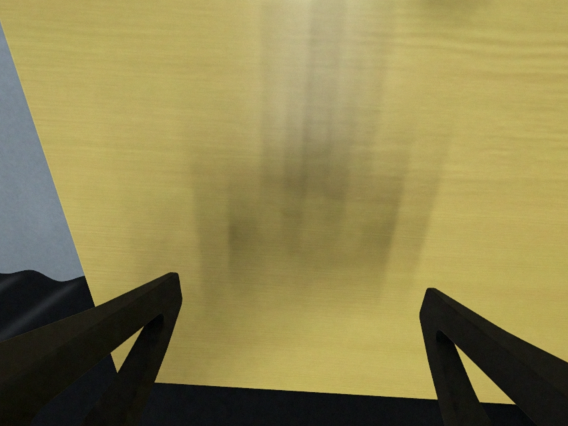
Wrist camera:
pixel (x=142, y=423) distance from lens: 74.3 centimeters.
distance camera to pixel (x=164, y=345): 10.7 centimeters.
pixel (x=164, y=345) to pixel (x=164, y=411) straight line: 80.8 centimeters.
pixel (x=364, y=275) or pixel (x=207, y=27) farther away: Pixel (x=364, y=275).
camera range to pixel (x=164, y=411): 75.7 centimeters.
3D dist pixel (x=536, y=33) to pixel (x=142, y=423): 94.0 centimeters.
closer to camera (pixel (x=278, y=362) vs pixel (x=536, y=33)): Pixel (x=536, y=33).
